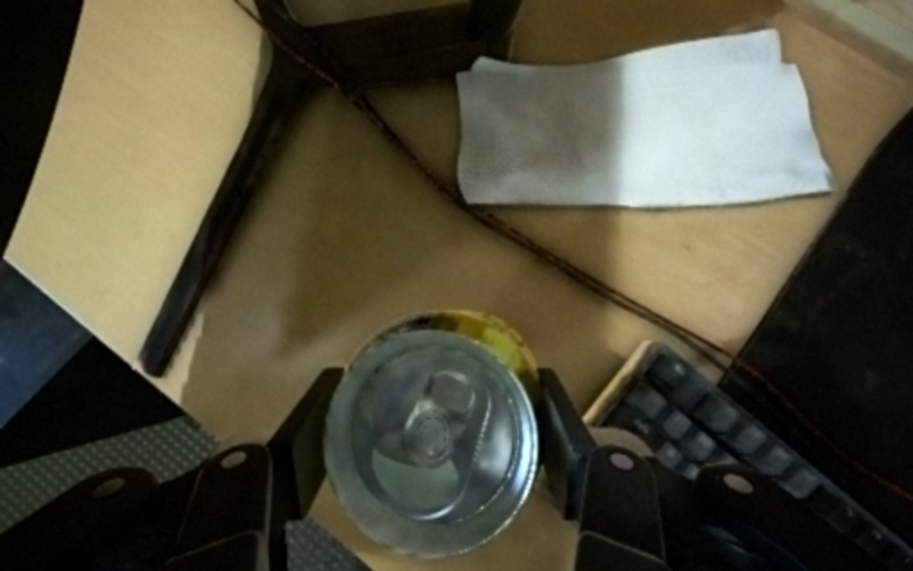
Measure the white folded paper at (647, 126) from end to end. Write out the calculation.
Actual size ≈ 29.5 cm
Edge pixels: (460, 145), (809, 110)
Size in pixels = √((809 − 460)² + (145 − 110)²) = 351 px
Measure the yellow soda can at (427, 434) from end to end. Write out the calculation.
Actual size ≈ 5.8 cm
Edge pixels: (324, 434), (545, 434)
Size in pixels = 545 − 324 = 221 px
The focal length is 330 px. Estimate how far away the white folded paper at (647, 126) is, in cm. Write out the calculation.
Depth = focal length × actual size / size in pixels = 330 × 29.5 / 351 = 27.7 cm
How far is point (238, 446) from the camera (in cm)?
6.8
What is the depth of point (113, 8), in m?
0.299
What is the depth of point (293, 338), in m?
0.255
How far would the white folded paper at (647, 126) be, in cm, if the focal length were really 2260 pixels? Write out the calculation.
Depth = focal length × actual size / size in pixels = 2260 × 29.5 / 351 = 189.9 cm
